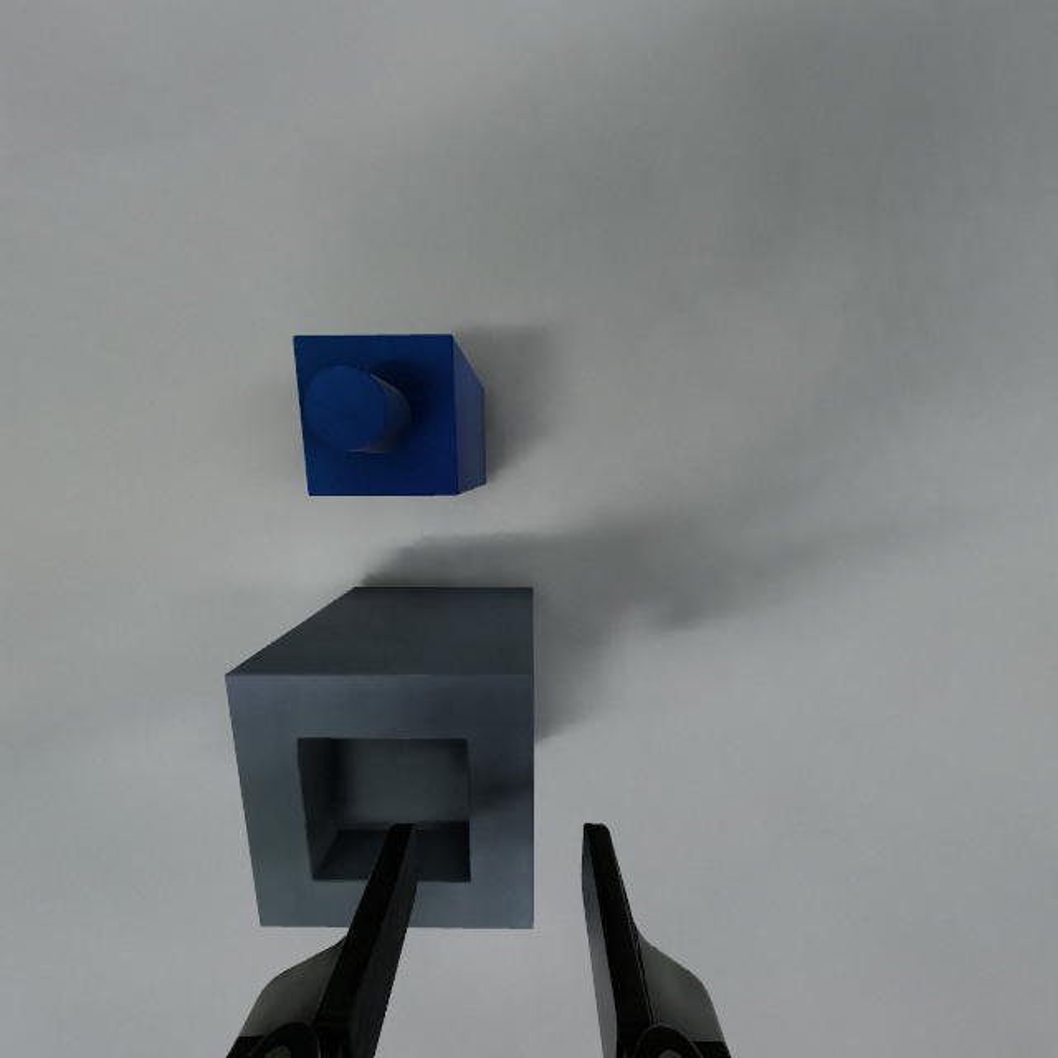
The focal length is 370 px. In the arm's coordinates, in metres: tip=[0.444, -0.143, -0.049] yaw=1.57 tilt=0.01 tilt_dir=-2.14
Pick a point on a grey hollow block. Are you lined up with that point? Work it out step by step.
Grey hollow block: pixel (386, 706)
Going straight down, the gripper lands at: (503, 810)
Gap right in the picture ≈ -0.034 m
Gap up in the picture ≈ 0.035 m
Picture right, in the arm's axes = (cos(yaw), sin(yaw)) = (cos(1.57), sin(1.57)) = (0.001, 1.000)
Picture up, in the arm's axes = (-sin(yaw), cos(yaw)) = (-1.000, 0.001)
Move = gap right × picture right + gap up × picture up = -0.034 × (0.001, 1.000) + 0.035 × (-1.000, 0.001) = (-0.035, -0.034) m
Goal = tip + move = (0.444, -0.143) + (-0.035, -0.034) = (0.409, -0.177) m
Distance to move = √((-0.035)² + (-0.034)²) = 0.049 m
Lined up (within 0.02 m)? 0.049 ≥ 0.02, so no
